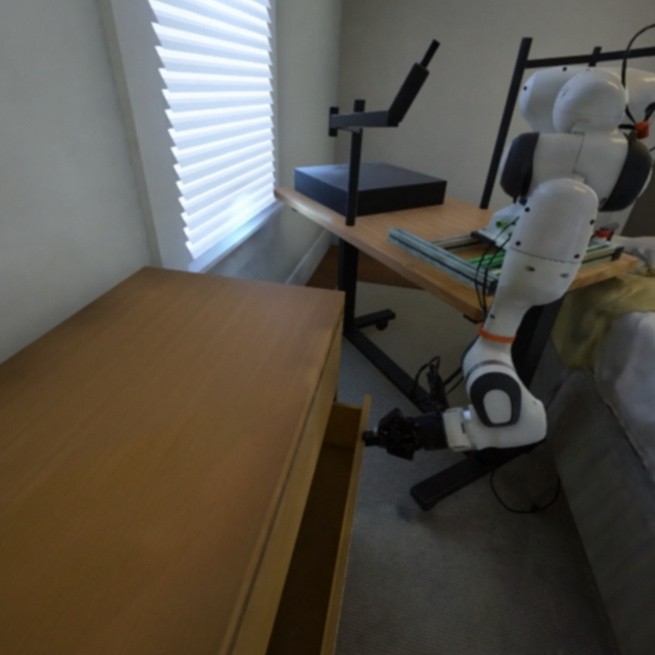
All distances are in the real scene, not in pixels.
[INFO] est. distance the spot at (132,596) to the spot at (15,222): 62.8 centimeters.
[INFO] the spot at (261,322) distance from lens: 72.8 centimeters.
[INFO] distance between the spot at (555,262) and the spot at (261,322): 49.8 centimeters.
[INFO] depth order the spot at (135,12) vs the spot at (555,262) - farther: The spot at (135,12).
[INFO] depth of the spot at (15,222): 65.4 centimeters.
[INFO] distance from camera to the spot at (188,367): 61.0 centimeters.
[INFO] the spot at (135,12) to the spot at (633,653) dist: 164.2 centimeters.
[INFO] distance camera to the spot at (132,596): 34.4 centimeters.
